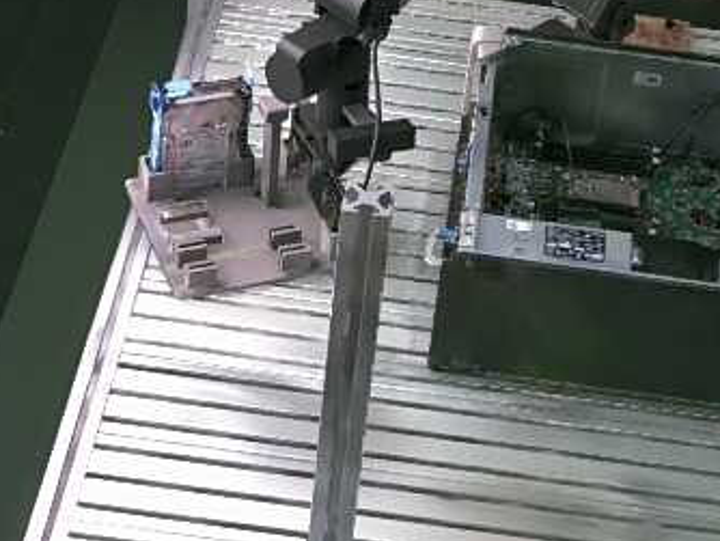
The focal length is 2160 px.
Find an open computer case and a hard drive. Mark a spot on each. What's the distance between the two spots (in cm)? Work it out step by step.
Open computer case: pixel (527, 281), depth ≈ 224.0 cm
Hard drive: pixel (180, 136), depth ≈ 244.0 cm
Gap in the image plane ≈ 41.6 cm
Depth gap = 244.0 − 224.0 = 20.0 cm
Straight-line distance = √(gap in the image plane² + depth gap²) = √(41.6² + 20.0²) = 46.2 cm
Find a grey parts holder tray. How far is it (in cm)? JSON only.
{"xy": [197, 246], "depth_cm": 239.9}
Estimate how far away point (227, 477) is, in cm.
218.4
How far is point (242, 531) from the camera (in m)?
2.131
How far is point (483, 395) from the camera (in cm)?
231.6
